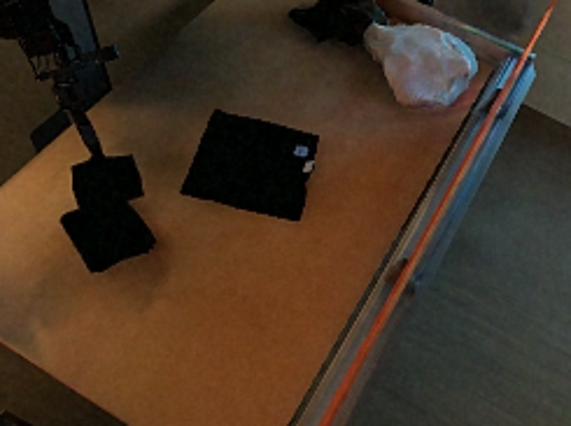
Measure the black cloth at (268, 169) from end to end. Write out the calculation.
True size ≈ 31.0 cm
Endpoints: (197, 151), (308, 179)
Size in pixels = √((308 - 197)² + (179 - 151)²) = 114 px
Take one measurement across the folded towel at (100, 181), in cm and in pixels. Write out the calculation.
True size ≈ 13.9 cm
Endpoints: (72, 187), (139, 174)
Size in pixels = √((139 - 72)² + (187 - 174)²) = 68 px
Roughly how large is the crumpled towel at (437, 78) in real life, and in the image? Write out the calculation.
True size ≈ 20.7 cm
Endpoints: (420, 109), (454, 48)
Size in pixels = √((454 - 420)² + (109 - 48)²) = 70 px
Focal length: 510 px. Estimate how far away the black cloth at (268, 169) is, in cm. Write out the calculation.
Distance from the camera = focal length × true size / size in pixels = 510 × 31.0 / 114 = 138.7 cm
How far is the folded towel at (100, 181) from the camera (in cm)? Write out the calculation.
Distance from the camera = focal length × true size / size in pixels = 510 × 13.9 / 68 = 104.2 cm
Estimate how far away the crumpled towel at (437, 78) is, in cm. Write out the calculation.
Distance from the camera = focal length × true size / size in pixels = 510 × 20.7 / 70 = 150.8 cm
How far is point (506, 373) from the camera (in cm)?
198.4
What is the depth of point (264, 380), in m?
1.12
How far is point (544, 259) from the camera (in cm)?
225.8
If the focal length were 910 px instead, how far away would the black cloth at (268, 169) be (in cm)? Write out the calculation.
Distance from the camera = focal length × true size / size in pixels = 910 × 31.0 / 114 = 247.5 cm
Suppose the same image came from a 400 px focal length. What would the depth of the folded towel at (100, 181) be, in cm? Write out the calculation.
Distance from the camera = focal length × true size / size in pixels = 400 × 13.9 / 68 = 81.8 cm
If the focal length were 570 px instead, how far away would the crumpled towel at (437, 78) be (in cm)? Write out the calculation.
Distance from the camera = focal length × true size / size in pixels = 570 × 20.7 / 70 = 168.6 cm
